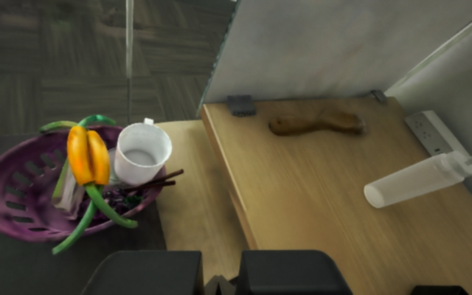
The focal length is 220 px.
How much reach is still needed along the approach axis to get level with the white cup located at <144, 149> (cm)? 24.9 centimetres
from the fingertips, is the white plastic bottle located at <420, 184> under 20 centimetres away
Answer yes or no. No
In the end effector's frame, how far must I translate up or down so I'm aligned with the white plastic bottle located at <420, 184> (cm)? Down 5.7 centimetres
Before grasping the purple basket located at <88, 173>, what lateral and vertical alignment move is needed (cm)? Left 14.8 centimetres, up 1.7 centimetres
